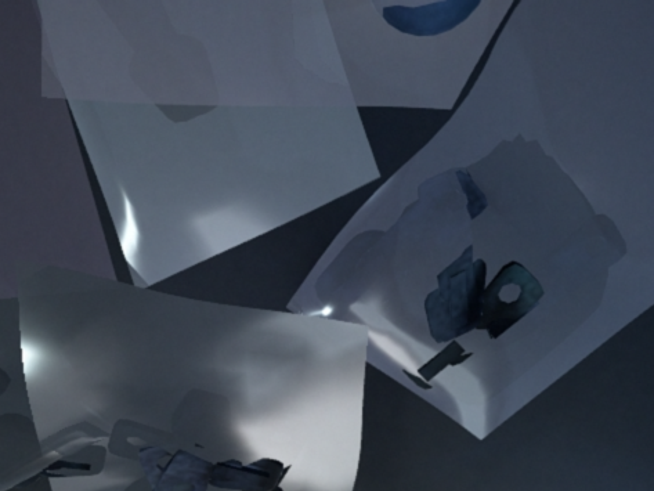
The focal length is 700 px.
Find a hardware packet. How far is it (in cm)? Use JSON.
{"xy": [177, 392], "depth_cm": 10.4}
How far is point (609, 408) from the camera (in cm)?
12.2
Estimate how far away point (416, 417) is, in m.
0.122
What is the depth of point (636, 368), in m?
0.118
